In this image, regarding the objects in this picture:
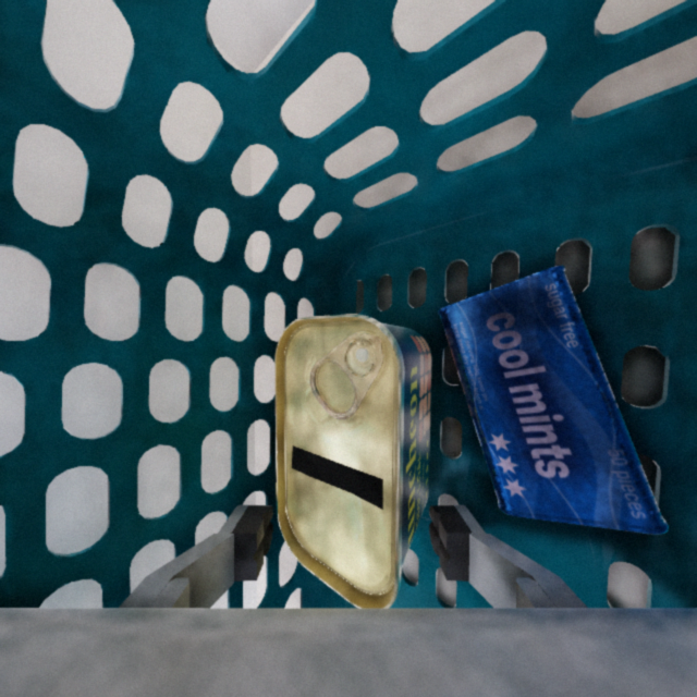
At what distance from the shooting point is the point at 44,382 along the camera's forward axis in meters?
0.060

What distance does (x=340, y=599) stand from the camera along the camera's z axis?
0.143 meters

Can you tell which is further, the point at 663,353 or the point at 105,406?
the point at 105,406

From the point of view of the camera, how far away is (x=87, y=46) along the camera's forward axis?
11.8cm

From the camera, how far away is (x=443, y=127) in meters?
0.064

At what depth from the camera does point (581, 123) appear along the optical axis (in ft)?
0.199

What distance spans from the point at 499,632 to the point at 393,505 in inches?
1.22

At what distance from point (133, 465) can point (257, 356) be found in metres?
0.054

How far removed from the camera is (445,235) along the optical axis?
0.102 m

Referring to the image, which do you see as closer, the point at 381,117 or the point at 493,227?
the point at 381,117

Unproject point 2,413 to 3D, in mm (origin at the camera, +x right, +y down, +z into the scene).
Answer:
(-155, 29, 100)

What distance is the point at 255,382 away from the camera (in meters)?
0.199

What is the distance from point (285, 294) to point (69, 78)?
6.15 inches

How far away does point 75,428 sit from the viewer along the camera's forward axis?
4.60 inches

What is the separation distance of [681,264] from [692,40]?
68 millimetres

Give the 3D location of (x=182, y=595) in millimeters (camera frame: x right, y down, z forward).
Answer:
(-45, 67, 61)

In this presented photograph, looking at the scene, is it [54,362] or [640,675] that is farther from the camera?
[54,362]
